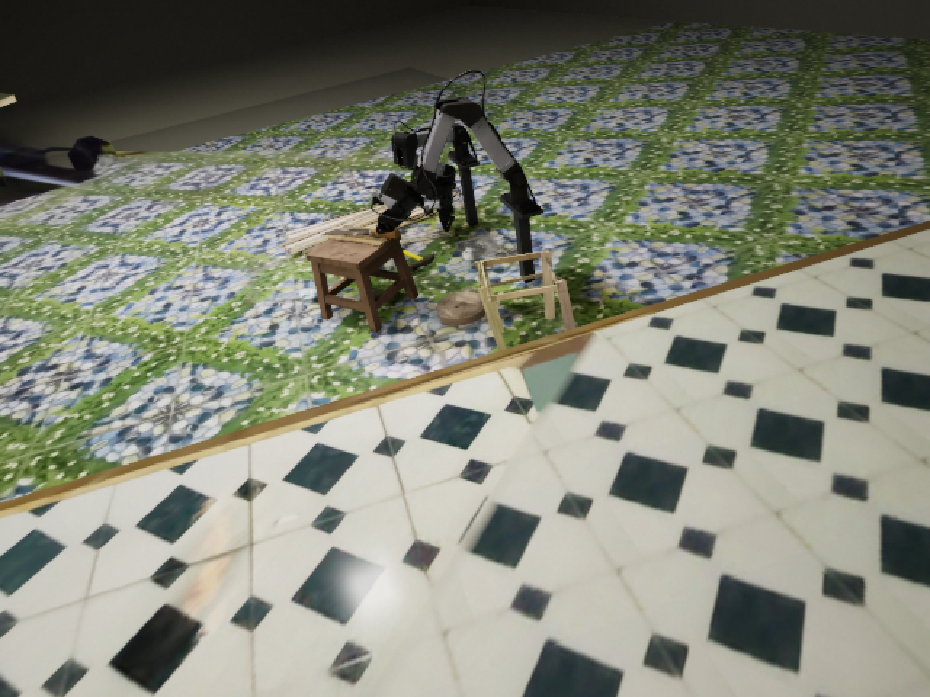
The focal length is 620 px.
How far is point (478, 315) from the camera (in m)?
2.12
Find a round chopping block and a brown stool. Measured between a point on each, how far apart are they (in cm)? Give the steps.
Round chopping block: at (459, 314), depth ≈ 211.9 cm
Brown stool: at (346, 265), depth ≈ 205.9 cm
Gap in the image plane ≈ 41.2 cm
Depth gap = 211.9 - 205.9 = 6.0 cm
Straight-line distance = sqrt(gap in the image plane^2 + depth gap^2) = sqrt(41.2^2 + 6.0^2) = 41.6 cm
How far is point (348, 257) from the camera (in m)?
2.07
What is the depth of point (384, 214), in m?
2.02
